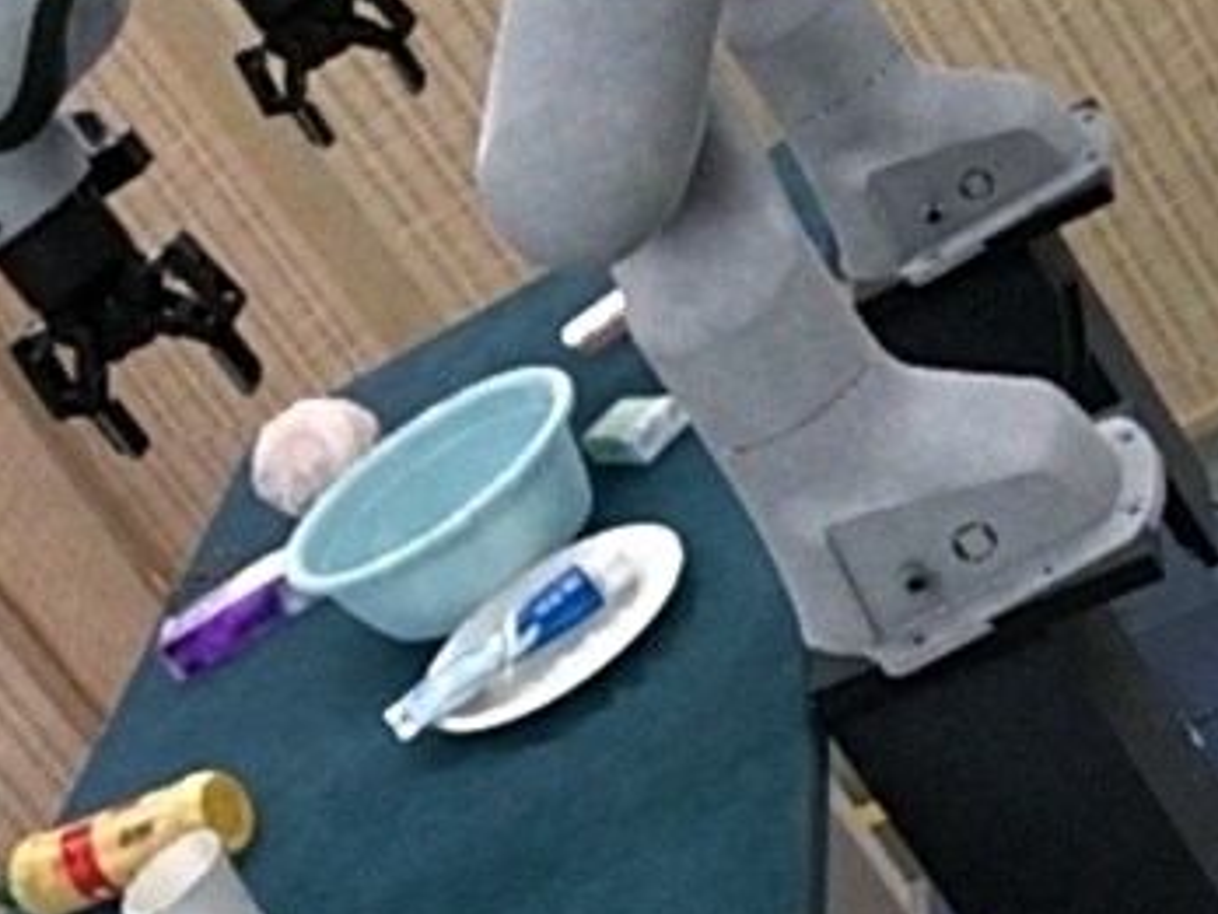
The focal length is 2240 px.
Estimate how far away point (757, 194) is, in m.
1.22
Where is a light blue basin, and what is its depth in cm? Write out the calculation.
Position in the image: (498, 492)
Opposite edges: (336, 599), (566, 426)
Apparent size = √((566 - 336)² + (599 - 426)²) = 288 px
Actual size ≈ 21.1 cm
Depth = focal length × actual size / apparent size = 2240 × 21.1 / 288 = 164.1 cm
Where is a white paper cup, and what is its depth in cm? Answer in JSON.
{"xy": [190, 905], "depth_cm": 135.6}
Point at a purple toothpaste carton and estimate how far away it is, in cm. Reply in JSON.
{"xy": [250, 593], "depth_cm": 188.4}
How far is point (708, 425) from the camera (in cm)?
123.2
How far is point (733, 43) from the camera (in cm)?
166.2
